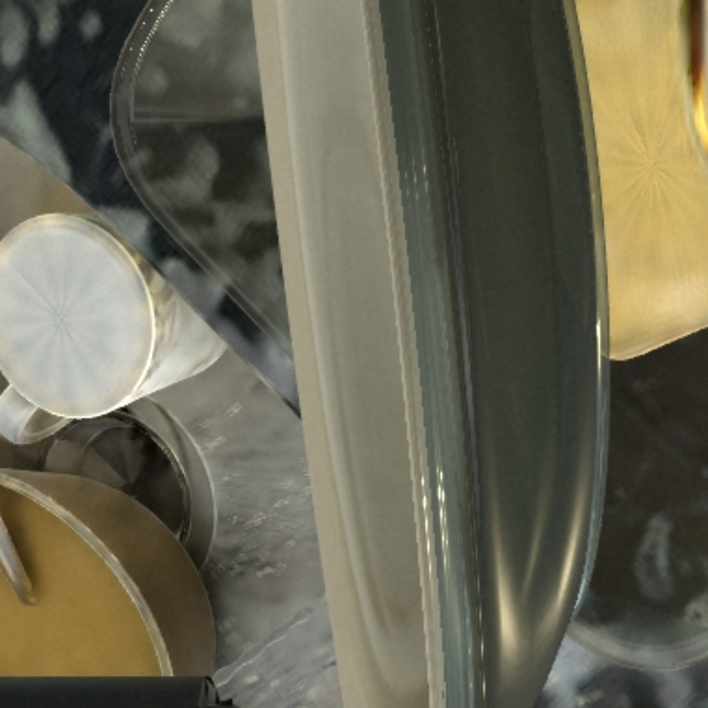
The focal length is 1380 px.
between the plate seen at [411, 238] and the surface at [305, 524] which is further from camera the surface at [305, 524]
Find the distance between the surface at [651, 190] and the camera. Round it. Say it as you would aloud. thirty-four centimetres
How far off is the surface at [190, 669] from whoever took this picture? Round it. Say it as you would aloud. sixty centimetres
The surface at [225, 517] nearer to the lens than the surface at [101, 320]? no
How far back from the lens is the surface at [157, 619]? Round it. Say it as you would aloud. fifty-eight centimetres
